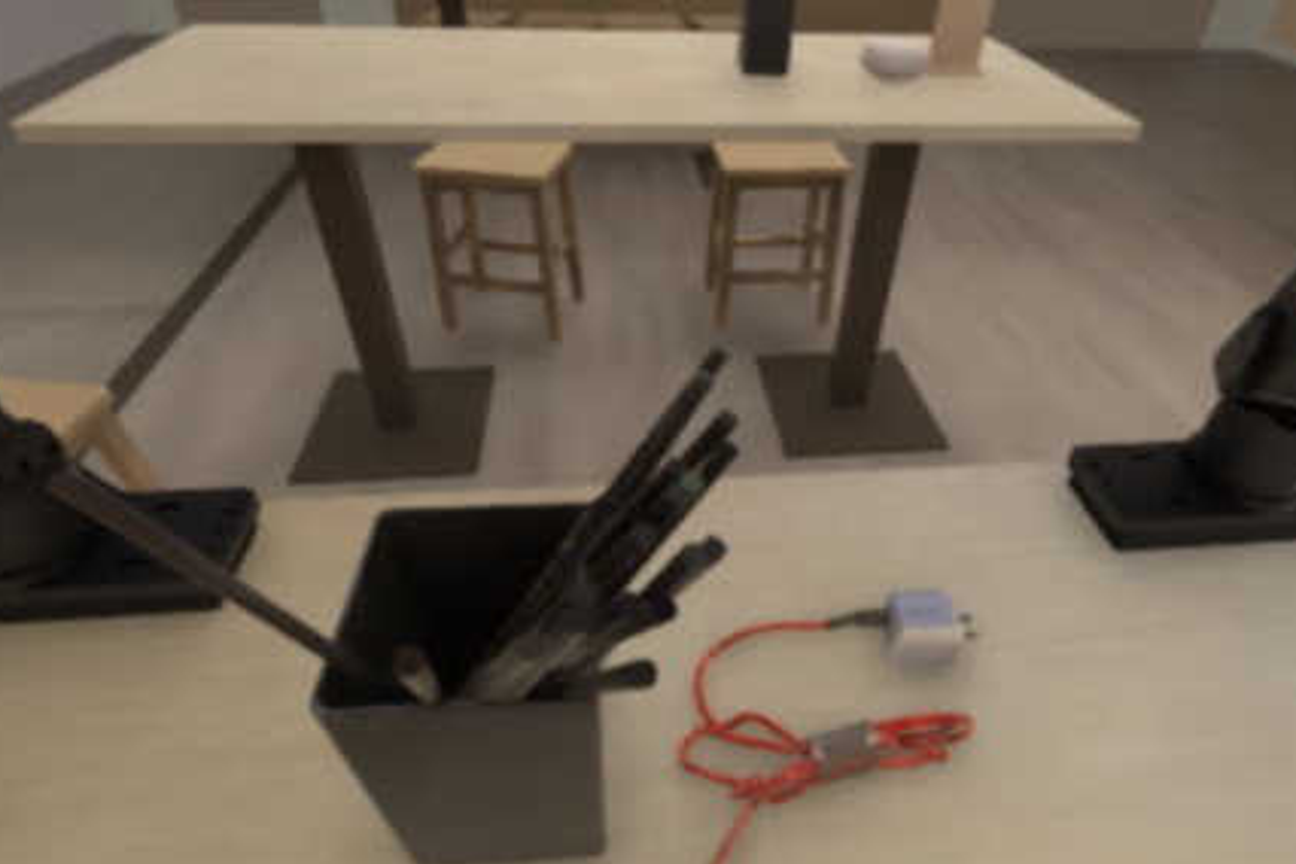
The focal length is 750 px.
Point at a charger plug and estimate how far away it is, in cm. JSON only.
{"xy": [914, 631], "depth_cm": 37.7}
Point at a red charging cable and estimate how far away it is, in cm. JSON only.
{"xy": [835, 746], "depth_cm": 33.3}
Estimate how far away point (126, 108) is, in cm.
103.8
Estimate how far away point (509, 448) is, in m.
1.650
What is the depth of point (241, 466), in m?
1.573
